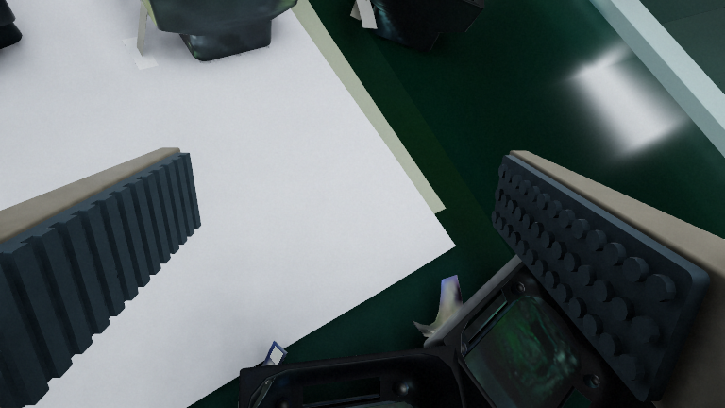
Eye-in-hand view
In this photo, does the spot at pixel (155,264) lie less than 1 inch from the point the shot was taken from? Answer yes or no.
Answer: No
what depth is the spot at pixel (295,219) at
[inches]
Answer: 8 inches
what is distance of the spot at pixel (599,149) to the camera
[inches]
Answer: 13 inches
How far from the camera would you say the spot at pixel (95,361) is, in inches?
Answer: 6 inches
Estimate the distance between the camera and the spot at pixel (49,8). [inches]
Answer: 9 inches
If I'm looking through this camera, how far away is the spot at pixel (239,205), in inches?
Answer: 8 inches
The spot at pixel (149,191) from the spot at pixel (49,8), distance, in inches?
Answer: 9 inches
